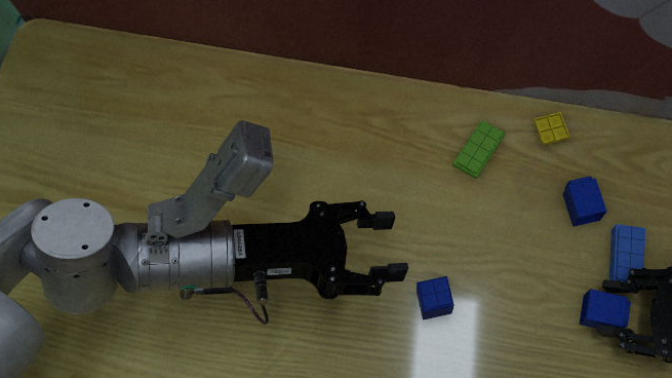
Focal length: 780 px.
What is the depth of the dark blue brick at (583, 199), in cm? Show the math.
Actual span ~ 5.3 cm
Opposite edges: (576, 178), (591, 222)
Span in the image = sqrt((591 - 576)**2 + (222 - 178)**2) = 46 px
Distance from the camera = focal length * actual span / span in the image = 780 * 5.3 / 46 = 89.9 cm
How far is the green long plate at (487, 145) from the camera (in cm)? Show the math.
Actual span ~ 6.3 cm
Opposite edges: (463, 172), (493, 126)
Span in the image = sqrt((493 - 463)**2 + (172 - 126)**2) = 55 px
Distance from the camera = focal length * actual span / span in the image = 780 * 6.3 / 55 = 89.3 cm
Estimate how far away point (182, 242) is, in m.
0.628
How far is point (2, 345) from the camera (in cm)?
54.3
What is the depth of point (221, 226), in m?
0.647
